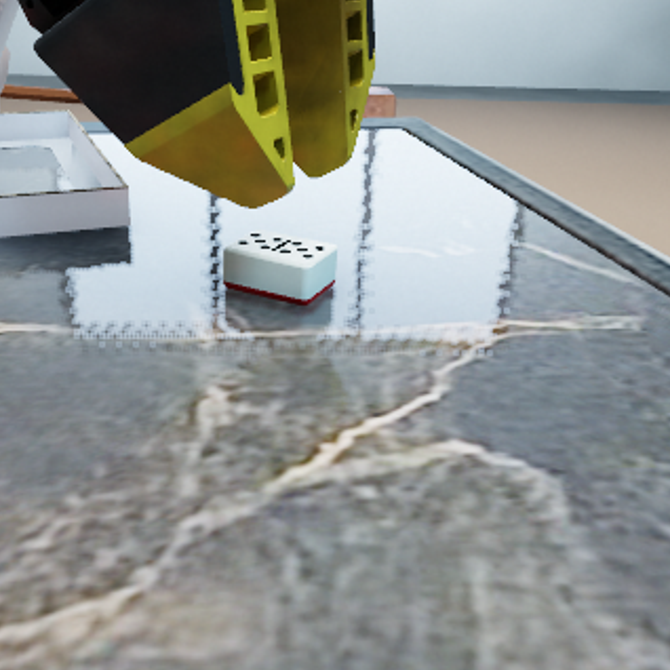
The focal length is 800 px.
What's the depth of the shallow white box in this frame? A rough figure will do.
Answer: 14 inches
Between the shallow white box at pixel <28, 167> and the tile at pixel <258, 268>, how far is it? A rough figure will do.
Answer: 7 inches
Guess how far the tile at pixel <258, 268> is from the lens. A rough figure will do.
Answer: 9 inches
